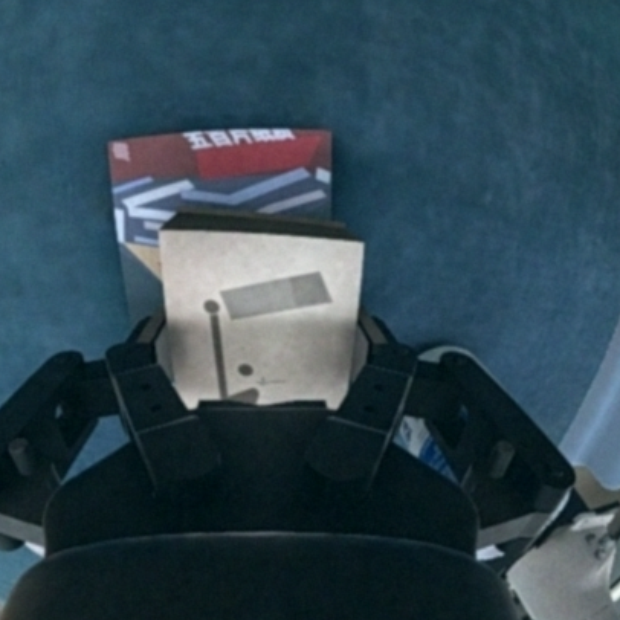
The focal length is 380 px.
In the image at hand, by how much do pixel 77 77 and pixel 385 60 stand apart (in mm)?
147

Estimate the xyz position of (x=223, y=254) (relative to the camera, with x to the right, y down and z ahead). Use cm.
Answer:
(-2.8, -1.8, 12.0)

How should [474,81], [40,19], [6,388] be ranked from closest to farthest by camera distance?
[40,19] < [474,81] < [6,388]

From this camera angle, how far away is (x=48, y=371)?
0.087 meters

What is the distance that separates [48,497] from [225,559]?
0.060 metres

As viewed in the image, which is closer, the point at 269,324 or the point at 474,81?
the point at 269,324

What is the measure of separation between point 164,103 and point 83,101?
0.041 m

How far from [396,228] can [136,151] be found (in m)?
0.130

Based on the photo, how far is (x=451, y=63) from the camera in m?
0.159

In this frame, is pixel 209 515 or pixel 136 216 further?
pixel 136 216

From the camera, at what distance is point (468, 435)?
9.2 cm

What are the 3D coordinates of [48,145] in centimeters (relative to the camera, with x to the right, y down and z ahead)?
(-12.3, -8.4, 14.1)

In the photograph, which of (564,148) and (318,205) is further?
(564,148)

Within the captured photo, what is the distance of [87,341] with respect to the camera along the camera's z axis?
185 mm

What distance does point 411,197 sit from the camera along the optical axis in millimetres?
185

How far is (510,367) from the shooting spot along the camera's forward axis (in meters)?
0.245

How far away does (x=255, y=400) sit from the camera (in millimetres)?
143

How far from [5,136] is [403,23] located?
0.207 meters

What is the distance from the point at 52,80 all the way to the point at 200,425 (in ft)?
0.586

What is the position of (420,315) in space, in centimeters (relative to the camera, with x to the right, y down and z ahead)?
(6.4, 0.3, 21.4)

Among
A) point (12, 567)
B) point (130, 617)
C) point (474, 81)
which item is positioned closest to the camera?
point (130, 617)

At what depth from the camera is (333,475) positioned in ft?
0.183

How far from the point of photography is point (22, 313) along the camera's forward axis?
17.1 cm
